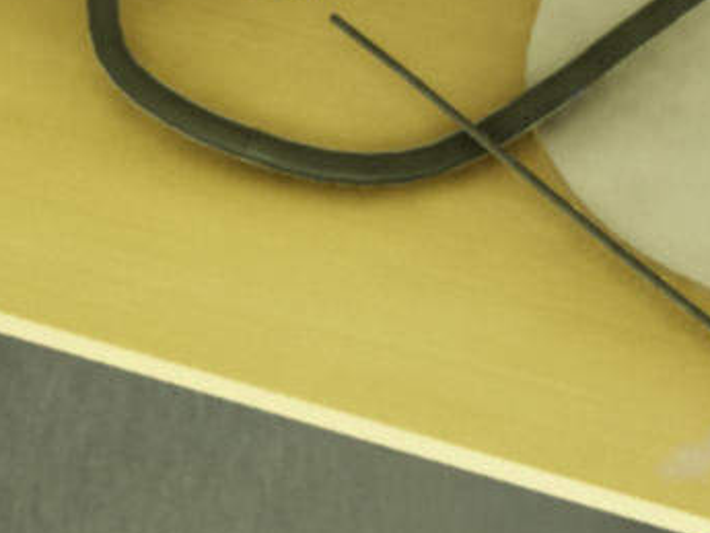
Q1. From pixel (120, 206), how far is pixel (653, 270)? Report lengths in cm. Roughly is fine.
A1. Around 20 cm.

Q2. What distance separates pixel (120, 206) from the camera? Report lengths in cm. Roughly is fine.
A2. Around 47 cm.

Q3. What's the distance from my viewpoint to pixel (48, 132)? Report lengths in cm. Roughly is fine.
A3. Around 49 cm.

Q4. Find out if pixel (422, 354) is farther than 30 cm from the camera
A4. Yes.

